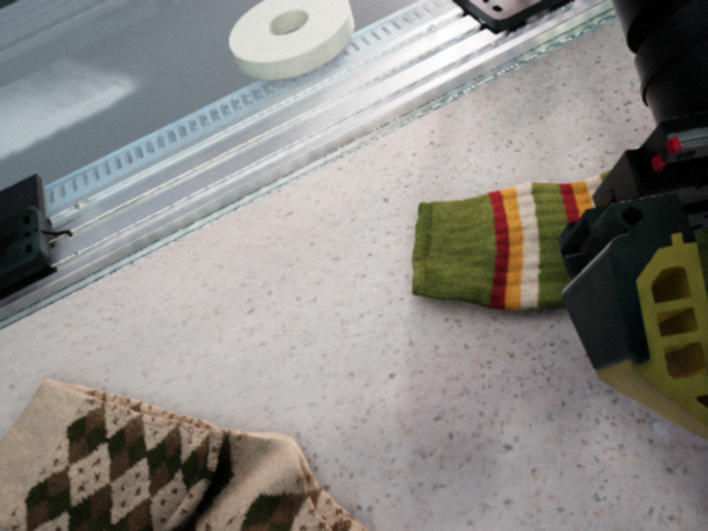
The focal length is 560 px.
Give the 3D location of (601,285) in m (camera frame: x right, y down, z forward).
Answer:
(0.079, 0.007, 0.178)

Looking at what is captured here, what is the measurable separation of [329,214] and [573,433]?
0.220m

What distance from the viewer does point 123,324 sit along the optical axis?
40.0 cm

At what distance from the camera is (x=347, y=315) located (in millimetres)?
357

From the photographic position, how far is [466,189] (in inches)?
15.50

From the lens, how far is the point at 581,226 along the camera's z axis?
20.2 centimetres

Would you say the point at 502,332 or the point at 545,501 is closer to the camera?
the point at 545,501

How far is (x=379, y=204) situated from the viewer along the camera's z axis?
1.332ft

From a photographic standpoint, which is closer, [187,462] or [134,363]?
[187,462]

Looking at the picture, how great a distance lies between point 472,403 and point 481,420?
0.035 ft

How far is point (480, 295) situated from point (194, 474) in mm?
188

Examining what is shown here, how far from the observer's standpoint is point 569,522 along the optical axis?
260 millimetres

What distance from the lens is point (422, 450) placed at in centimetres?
29.6

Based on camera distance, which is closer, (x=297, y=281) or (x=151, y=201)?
(x=297, y=281)

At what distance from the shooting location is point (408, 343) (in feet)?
1.099

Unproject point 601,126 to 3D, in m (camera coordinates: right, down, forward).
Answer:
(0.175, -0.098, 0.396)

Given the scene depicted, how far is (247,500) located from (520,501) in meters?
0.138
